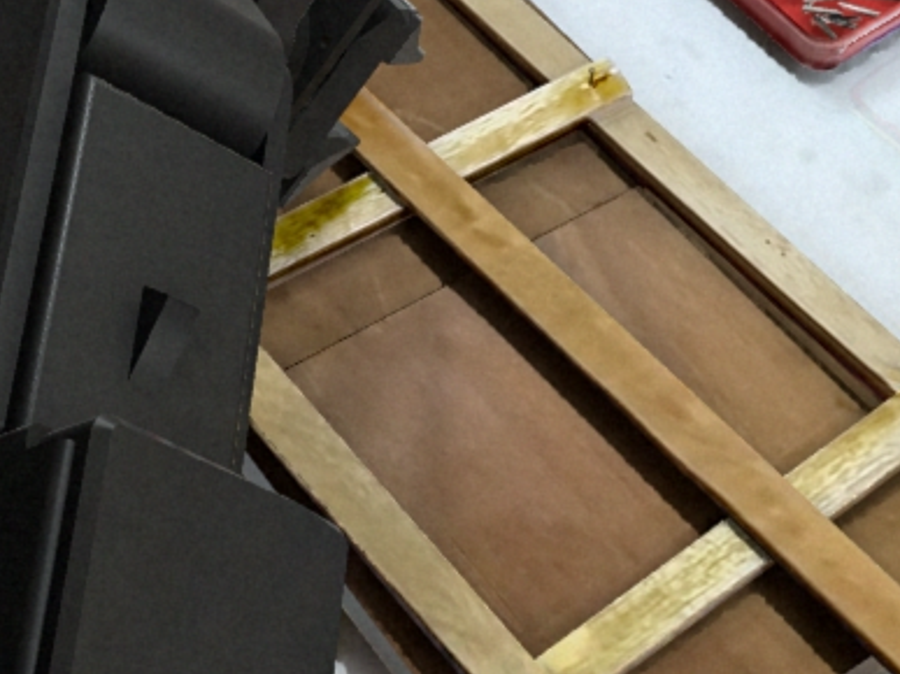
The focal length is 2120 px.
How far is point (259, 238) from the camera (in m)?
0.547
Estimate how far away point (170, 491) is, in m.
0.455
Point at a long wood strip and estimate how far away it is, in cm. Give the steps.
Pixel: (782, 514)
Endpoints: (735, 525), (782, 476)
Apparent size = sqrt((782 - 735)^2 + (525 - 476)^2) = 68 px
Physical size: about 2.4 cm
Depth = focal length * physical size / apparent size = 2120 * 2.4 / 68 = 74.8 cm
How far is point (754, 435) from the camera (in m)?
0.767
